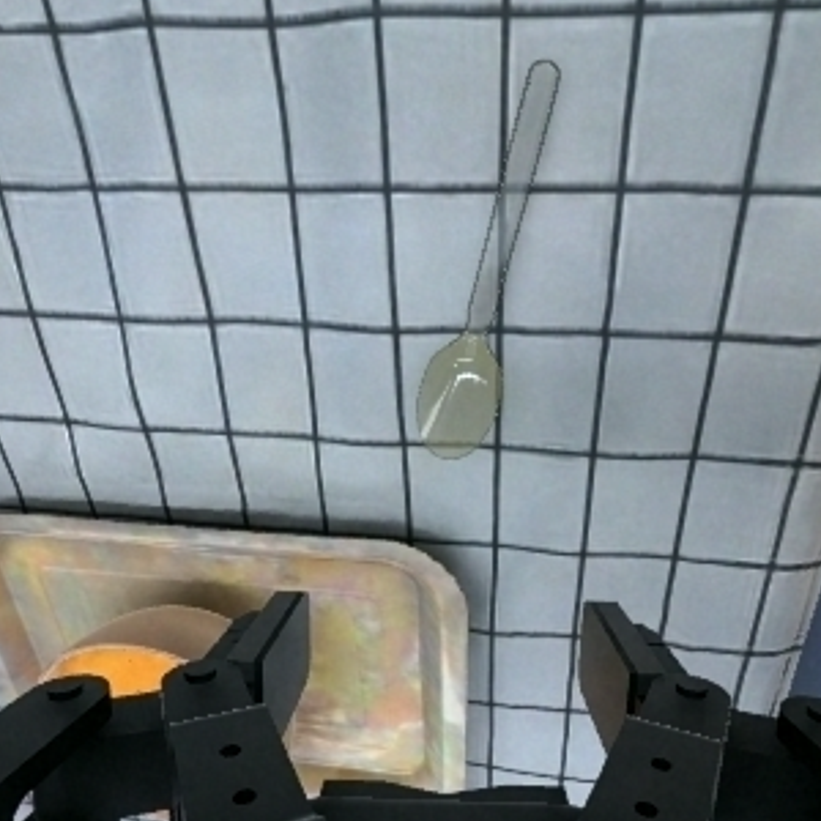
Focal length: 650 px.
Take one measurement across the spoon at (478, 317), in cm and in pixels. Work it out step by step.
True span ≈ 13.4 cm
Edges: (443, 459), (543, 60)
Span in the image = √((543 - 443)² + (459 - 60)²) = 411 px
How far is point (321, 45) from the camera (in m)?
0.203
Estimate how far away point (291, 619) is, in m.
0.133
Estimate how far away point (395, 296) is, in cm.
23.3
